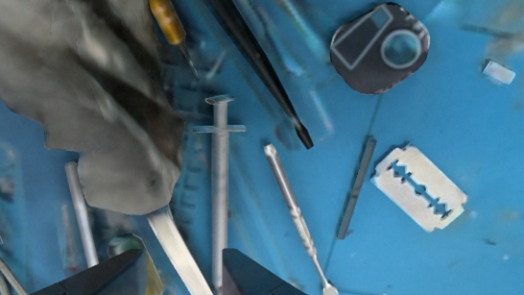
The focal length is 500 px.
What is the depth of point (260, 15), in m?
0.181
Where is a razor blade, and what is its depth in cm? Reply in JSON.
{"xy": [418, 165], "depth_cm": 20.1}
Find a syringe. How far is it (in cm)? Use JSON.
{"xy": [220, 201], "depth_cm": 20.1}
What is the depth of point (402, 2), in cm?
18.0
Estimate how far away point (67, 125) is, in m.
0.154
